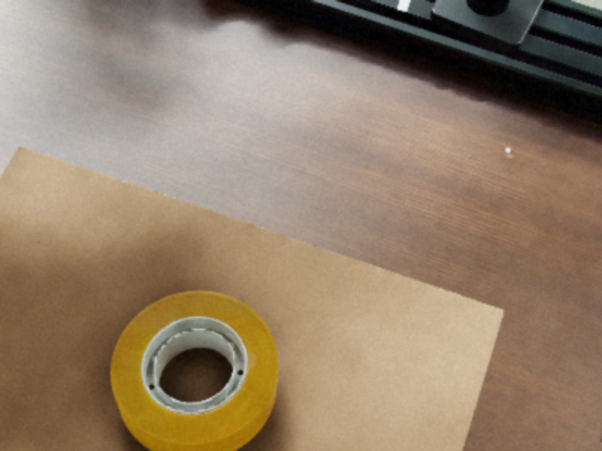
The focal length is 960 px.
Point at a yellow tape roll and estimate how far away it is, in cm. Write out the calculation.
Location: (180, 312)
Opposite edges: (110, 376), (277, 376)
Size in pixels = 277 − 110 = 167 px
Physical size ≈ 5.4 cm
Distance = focal length × physical size / size in pixels = 960 × 5.4 / 167 = 31.0 cm
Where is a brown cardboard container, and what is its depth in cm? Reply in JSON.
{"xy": [32, 433], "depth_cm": 32.3}
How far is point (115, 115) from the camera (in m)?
0.509
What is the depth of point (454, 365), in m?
0.338
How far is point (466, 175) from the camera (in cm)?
49.9
